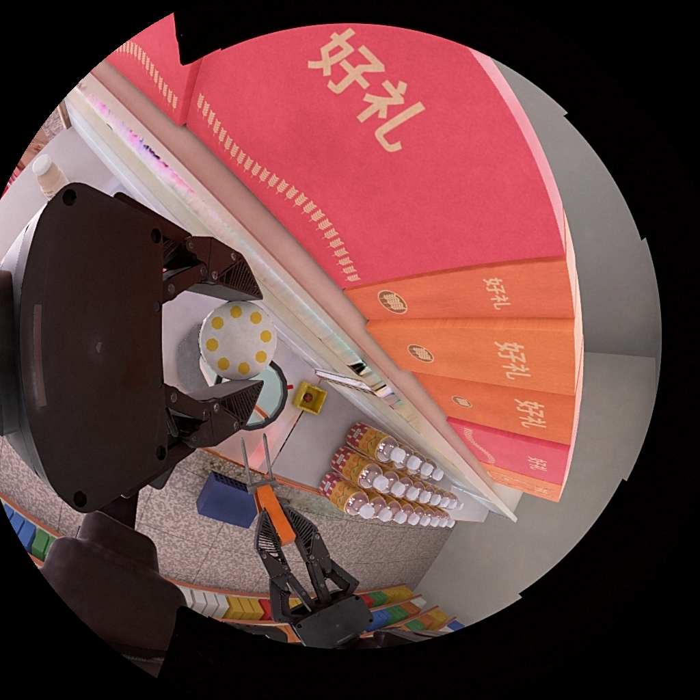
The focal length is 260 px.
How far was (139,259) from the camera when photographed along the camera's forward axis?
0.056 meters

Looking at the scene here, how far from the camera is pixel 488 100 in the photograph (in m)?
0.098

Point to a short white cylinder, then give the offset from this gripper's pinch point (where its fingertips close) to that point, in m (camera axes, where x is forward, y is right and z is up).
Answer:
(238, 326), offset (-0.014, -0.004, 0.010)

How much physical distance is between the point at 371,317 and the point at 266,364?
277mm

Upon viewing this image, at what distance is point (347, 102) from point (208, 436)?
10.22 inches

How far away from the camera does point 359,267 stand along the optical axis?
0.345m

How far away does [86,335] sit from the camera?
39mm

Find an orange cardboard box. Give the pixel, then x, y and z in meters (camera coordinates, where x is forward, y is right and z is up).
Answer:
[477, 346], at (0.311, 0.164, 0.005)

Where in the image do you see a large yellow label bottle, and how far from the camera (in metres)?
(351, 459), 0.623 metres

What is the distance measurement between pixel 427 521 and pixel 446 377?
557 mm

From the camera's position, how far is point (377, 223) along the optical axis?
0.260 meters

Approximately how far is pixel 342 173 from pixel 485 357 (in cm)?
28.3

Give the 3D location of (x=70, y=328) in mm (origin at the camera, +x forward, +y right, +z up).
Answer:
(34, -62, 5)

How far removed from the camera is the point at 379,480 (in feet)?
1.806

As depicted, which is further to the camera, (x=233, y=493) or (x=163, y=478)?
(x=233, y=493)

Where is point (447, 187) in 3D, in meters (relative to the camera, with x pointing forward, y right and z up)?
(0.180, 0.081, 0.135)

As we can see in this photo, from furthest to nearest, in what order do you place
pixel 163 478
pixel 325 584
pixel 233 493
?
pixel 233 493
pixel 163 478
pixel 325 584

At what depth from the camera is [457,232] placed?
0.697ft

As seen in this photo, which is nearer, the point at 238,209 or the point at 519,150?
the point at 519,150

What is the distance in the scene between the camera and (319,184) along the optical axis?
0.251 m

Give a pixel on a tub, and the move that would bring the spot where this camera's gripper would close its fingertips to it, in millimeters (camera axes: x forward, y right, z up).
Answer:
(303,387), offset (390, -27, -92)
